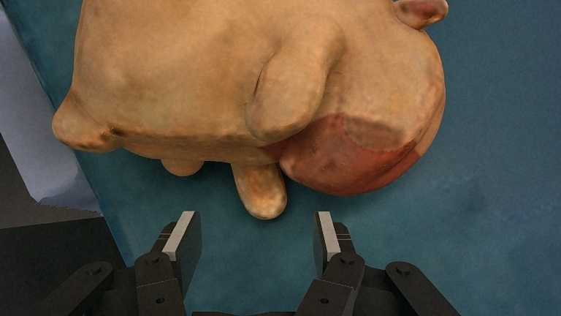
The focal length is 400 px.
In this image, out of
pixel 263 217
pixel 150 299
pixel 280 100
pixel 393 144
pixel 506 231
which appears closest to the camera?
pixel 150 299

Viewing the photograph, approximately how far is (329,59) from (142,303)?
12.8 cm

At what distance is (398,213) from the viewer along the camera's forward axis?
0.928 ft

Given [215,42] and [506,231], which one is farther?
[506,231]

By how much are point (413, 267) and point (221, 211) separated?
0.551ft

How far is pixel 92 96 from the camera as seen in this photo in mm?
174

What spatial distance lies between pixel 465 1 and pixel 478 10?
12 millimetres

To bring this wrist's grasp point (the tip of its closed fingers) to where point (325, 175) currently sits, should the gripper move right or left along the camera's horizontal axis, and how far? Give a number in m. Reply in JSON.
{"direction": "right", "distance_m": 0.034}

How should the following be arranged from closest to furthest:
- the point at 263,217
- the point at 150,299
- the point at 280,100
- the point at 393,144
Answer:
the point at 150,299
the point at 280,100
the point at 393,144
the point at 263,217

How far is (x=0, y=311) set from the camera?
1.101 ft

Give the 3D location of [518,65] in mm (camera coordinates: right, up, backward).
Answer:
(175, 68, -294)

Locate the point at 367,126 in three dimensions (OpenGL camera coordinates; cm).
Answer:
(4.1, 1.5, -18.8)

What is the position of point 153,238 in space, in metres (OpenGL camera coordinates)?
(-0.089, -0.056, -0.279)

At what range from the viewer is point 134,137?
188mm

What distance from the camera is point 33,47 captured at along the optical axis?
0.292 m

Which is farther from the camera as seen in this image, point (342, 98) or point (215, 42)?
point (342, 98)

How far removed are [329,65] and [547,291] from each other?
231 millimetres

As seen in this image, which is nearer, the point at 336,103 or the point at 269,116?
the point at 269,116

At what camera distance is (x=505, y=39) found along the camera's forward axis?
0.296 meters

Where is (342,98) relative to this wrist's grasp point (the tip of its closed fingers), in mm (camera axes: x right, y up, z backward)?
(41, 64, -12)

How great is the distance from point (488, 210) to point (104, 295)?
0.835ft

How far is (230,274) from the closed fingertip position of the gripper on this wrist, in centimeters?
10.6

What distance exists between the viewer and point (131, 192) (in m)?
0.282

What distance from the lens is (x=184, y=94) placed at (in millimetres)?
172

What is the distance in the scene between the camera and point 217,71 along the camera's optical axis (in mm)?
174

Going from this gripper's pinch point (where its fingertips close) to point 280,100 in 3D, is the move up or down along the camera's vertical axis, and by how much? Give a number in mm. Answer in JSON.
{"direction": "up", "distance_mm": 59}

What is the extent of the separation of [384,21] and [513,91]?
154 millimetres
